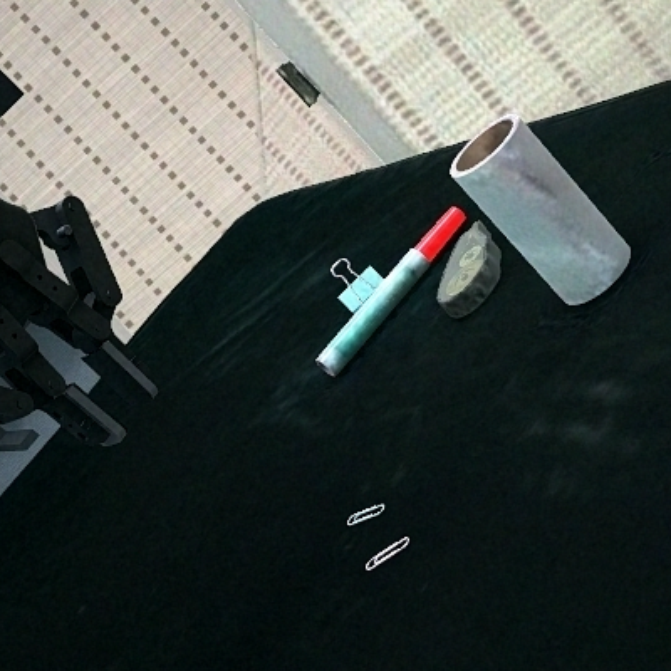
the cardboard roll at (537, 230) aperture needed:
44 mm.
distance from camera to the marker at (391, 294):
855 mm.
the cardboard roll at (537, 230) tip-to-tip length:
106 mm.
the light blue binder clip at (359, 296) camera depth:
906 mm.
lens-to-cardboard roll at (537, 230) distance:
656 mm.
